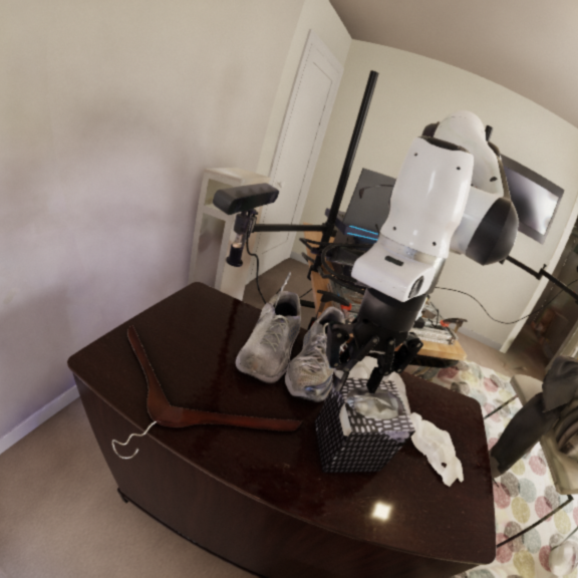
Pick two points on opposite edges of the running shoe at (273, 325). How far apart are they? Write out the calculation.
True span ≈ 9.7 cm
Edge pixels: (258, 318), (295, 337)
Span in the image = √((295 - 258)² + (337 - 318)²) = 42 px
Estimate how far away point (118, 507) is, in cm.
80.1
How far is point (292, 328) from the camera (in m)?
0.68
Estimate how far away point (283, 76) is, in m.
1.64
